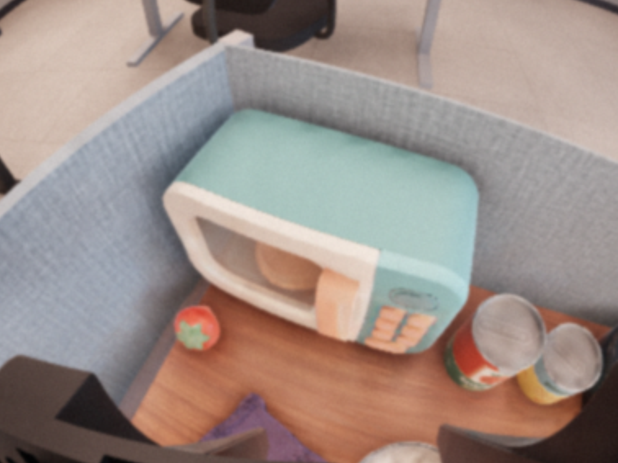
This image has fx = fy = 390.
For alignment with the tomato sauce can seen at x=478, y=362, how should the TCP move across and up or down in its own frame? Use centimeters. right 9.9 centimeters, down 6.7 centimeters
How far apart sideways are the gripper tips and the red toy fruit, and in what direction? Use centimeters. left 13.1 centimeters
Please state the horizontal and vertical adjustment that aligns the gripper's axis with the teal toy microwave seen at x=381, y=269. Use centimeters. right 2.0 centimeters, up 2.7 centimeters
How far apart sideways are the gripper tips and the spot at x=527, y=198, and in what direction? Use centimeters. right 14.3 centimeters
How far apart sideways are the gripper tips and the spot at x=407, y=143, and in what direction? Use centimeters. right 4.7 centimeters
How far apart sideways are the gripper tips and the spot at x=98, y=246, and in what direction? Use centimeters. left 19.7 centimeters
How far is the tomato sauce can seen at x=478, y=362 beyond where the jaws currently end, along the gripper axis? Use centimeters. 12.0 centimeters
